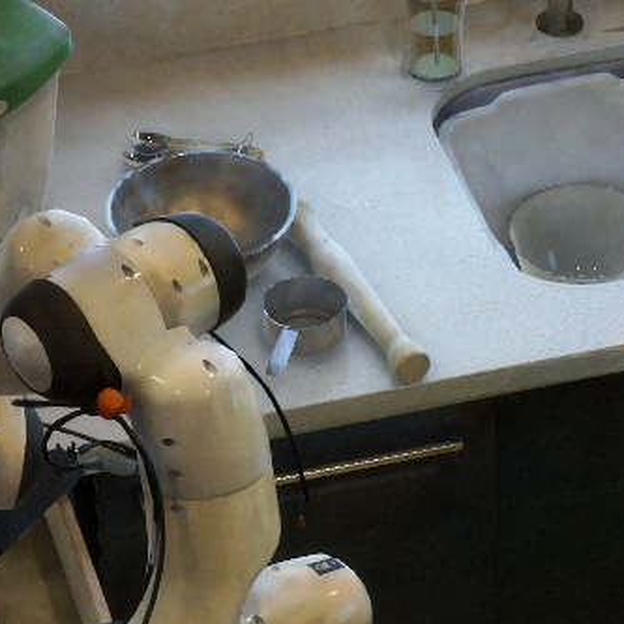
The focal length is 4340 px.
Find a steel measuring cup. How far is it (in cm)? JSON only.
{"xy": [312, 315], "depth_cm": 440.4}
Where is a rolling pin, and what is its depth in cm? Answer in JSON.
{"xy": [362, 306], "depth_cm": 436.8}
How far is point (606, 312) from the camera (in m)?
4.408
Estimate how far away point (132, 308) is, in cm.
354.2
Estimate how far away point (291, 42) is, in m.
4.782
